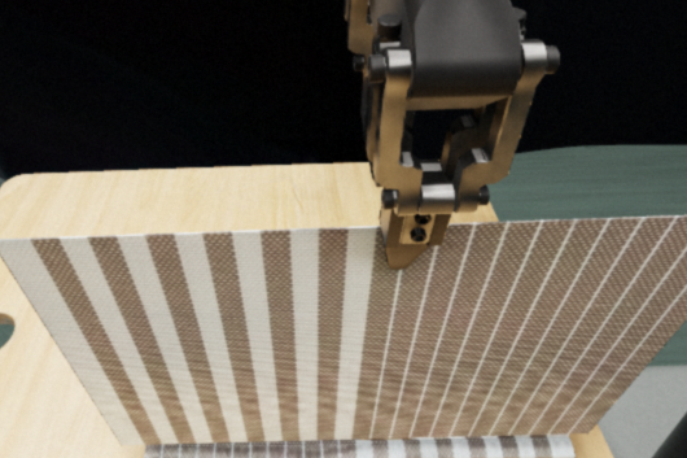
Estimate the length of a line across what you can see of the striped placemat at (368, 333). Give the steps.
True size ≈ 30.4 cm
Edges: (57, 344), (684, 322)
Size in the image = sqrt((684 - 57)^2 + (344 - 322)^2) = 627 px
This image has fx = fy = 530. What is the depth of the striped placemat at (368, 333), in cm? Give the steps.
Depth = focal length * true size / size in the image = 530 * 30.4 / 627 = 25.7 cm
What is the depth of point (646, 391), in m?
0.789
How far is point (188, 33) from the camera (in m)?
1.461
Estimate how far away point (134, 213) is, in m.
0.620
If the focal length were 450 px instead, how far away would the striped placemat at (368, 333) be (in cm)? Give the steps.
Depth = focal length * true size / size in the image = 450 * 30.4 / 627 = 21.8 cm
